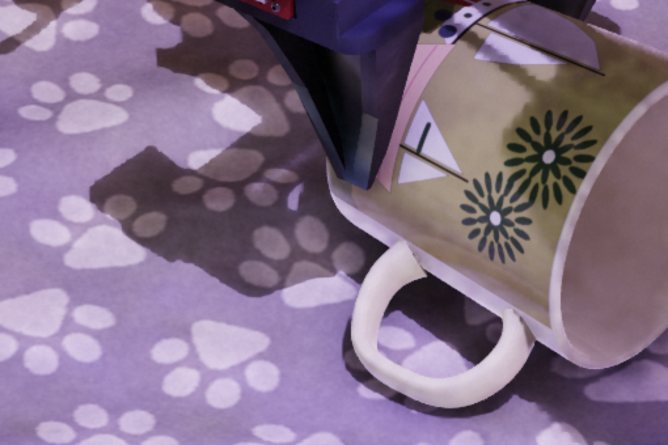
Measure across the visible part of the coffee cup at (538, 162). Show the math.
Real size ≈ 11.2 cm
Opposite edges: (447, 408), (590, 24)
Apparent size = √((590 - 447)² + (408 - 24)²) = 410 px
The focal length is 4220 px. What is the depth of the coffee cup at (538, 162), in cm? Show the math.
Distance from the camera = focal length × real size / apparent size = 4220 × 11.2 / 410 = 115.3 cm
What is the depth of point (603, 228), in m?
1.199
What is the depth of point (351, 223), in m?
1.205
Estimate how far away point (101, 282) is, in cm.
118.3
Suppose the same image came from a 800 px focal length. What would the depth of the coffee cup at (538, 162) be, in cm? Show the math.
Distance from the camera = focal length × real size / apparent size = 800 × 11.2 / 410 = 21.9 cm
